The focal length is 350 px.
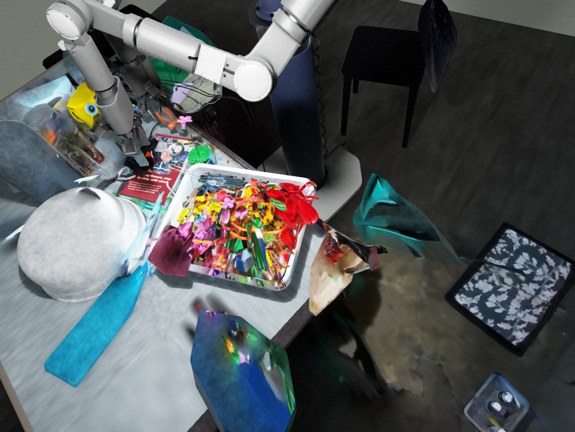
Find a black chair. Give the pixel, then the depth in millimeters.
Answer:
(414, 50), 1547 millimeters

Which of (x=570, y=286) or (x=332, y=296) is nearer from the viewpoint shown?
(x=332, y=296)

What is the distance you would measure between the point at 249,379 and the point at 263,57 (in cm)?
66.1

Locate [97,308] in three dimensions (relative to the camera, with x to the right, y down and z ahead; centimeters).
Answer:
(-48.0, 23.4, 87.6)

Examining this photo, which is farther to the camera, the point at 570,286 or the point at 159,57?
the point at 570,286

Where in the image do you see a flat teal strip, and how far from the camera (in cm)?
[72, 352], 83.2 cm

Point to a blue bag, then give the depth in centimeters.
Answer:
(259, 387), 73.1 centimeters

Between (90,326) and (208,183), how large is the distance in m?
0.461

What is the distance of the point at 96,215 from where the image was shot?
890 mm

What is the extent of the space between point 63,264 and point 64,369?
0.247 metres

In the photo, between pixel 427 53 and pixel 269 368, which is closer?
pixel 269 368

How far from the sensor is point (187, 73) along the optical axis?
152.2cm

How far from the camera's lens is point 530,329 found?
1318 millimetres

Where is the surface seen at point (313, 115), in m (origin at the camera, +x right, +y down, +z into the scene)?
(0.097, -0.381, 1.316)

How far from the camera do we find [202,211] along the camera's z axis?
3.122 feet

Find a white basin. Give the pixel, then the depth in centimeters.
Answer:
(75,267), 83.5 centimeters

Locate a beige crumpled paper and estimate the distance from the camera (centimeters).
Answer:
(331,270), 85.0 centimeters

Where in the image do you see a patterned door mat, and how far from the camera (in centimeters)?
[512, 304], 136.8 centimeters

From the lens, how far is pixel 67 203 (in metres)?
0.923

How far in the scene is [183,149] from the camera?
1.098 m

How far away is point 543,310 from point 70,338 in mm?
1604

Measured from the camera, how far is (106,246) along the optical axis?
0.864 m

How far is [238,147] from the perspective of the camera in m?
1.855
